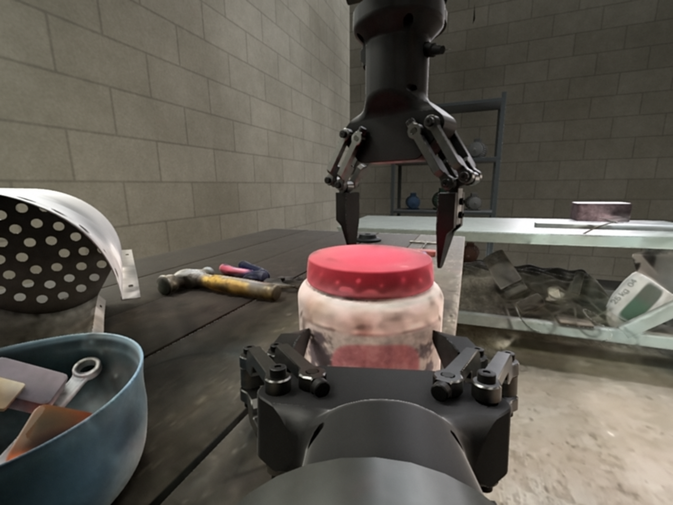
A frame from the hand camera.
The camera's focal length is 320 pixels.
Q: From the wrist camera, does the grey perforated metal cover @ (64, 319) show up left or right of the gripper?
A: left
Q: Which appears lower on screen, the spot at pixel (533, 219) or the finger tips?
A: the finger tips
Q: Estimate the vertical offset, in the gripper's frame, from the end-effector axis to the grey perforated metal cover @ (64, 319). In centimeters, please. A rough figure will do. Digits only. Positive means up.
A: -5
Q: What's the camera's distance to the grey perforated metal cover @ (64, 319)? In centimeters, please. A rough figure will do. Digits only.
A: 43
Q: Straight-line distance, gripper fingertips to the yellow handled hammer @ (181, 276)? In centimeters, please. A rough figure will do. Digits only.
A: 42
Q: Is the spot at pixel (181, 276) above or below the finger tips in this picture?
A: above
